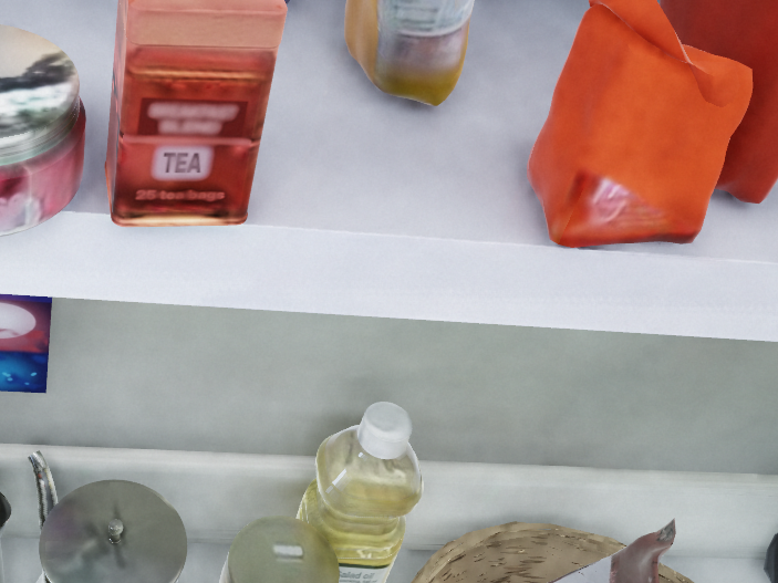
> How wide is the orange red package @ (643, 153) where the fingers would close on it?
5.8 centimetres
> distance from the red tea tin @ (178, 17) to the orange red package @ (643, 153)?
15.5 centimetres
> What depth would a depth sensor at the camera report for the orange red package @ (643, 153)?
32.6 centimetres
